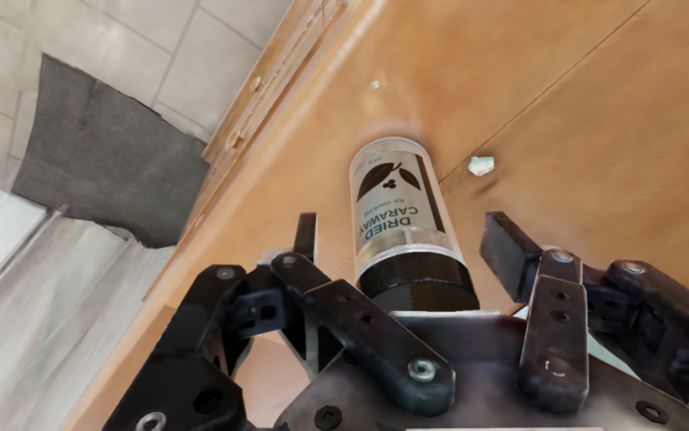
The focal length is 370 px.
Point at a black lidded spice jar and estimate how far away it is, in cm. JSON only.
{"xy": [399, 168], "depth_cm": 16.3}
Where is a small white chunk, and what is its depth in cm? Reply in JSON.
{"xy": [475, 167], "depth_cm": 19.2}
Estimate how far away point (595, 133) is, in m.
0.187
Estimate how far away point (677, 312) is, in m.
0.095
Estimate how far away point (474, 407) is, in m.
0.071
